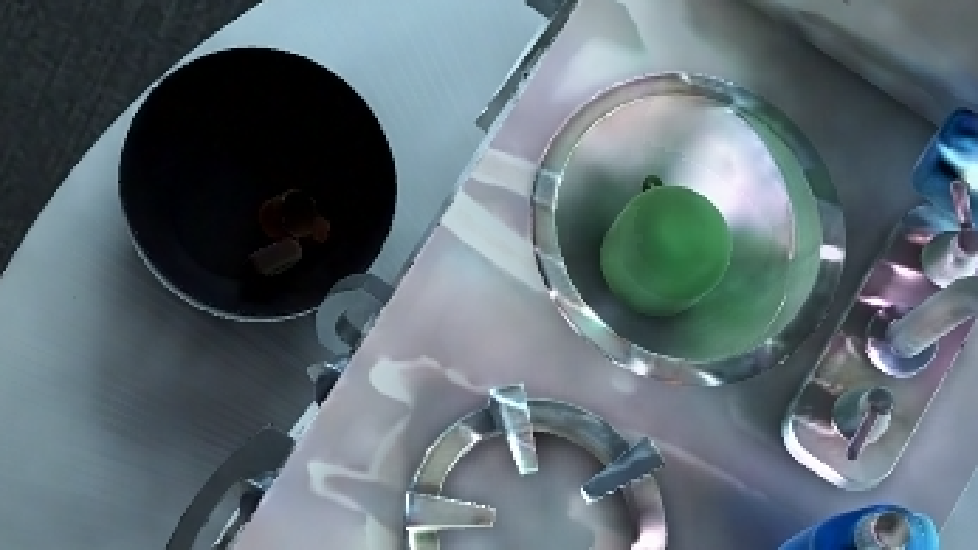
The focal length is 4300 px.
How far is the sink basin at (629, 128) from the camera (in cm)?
220.9
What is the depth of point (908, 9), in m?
2.18
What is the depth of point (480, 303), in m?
2.20
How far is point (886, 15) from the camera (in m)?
2.20
